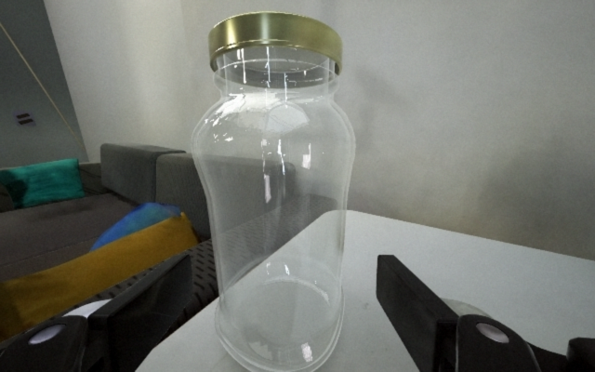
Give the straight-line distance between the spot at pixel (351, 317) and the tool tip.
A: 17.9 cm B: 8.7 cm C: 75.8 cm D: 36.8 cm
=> B
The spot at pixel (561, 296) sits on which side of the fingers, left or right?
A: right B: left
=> A
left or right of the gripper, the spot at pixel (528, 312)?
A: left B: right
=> B
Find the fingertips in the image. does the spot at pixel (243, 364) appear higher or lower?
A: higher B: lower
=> B
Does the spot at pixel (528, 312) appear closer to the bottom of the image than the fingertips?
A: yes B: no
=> A
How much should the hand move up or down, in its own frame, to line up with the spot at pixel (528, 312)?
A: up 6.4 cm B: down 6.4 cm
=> B
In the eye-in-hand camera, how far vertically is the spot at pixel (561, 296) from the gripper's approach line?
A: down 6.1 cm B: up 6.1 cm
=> A
